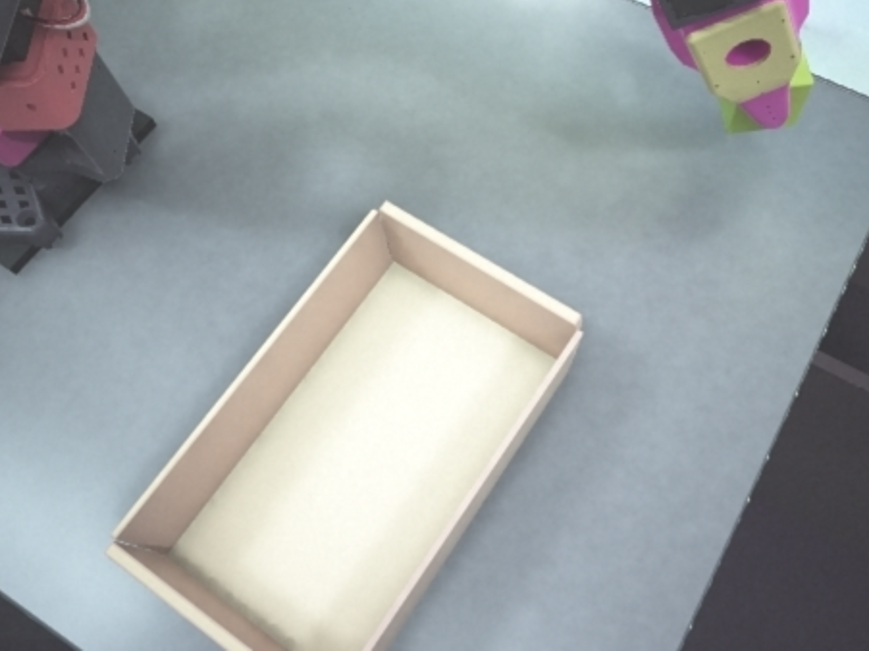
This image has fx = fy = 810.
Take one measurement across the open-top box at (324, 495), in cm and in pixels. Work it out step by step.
Real span ≈ 16.8 cm
Edge pixels: (211, 639), (503, 269)
Span in the image = sqrt((503 - 211)^2 + (639 - 269)^2) = 471 px
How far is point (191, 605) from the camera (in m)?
0.28
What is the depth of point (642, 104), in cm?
41.3
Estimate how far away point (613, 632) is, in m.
0.32
